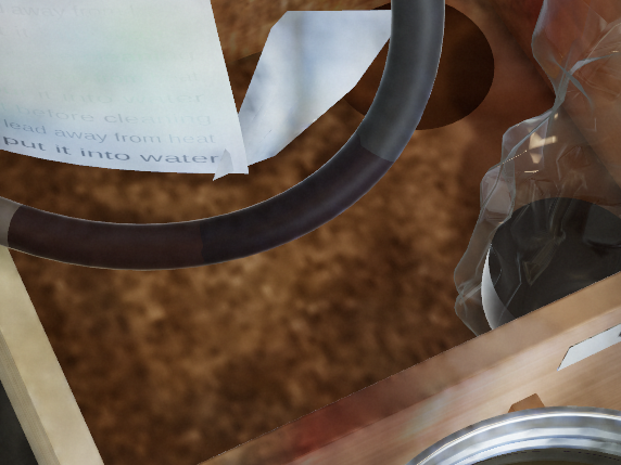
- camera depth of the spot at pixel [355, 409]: 26.2 cm
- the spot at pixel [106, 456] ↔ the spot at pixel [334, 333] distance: 7.4 cm
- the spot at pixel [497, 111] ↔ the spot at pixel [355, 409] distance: 19.2 cm
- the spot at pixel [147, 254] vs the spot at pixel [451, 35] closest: The spot at pixel [147, 254]
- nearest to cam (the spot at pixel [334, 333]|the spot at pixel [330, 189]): The spot at pixel [330, 189]
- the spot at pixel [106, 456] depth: 36.6 cm
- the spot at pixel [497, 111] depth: 43.2 cm
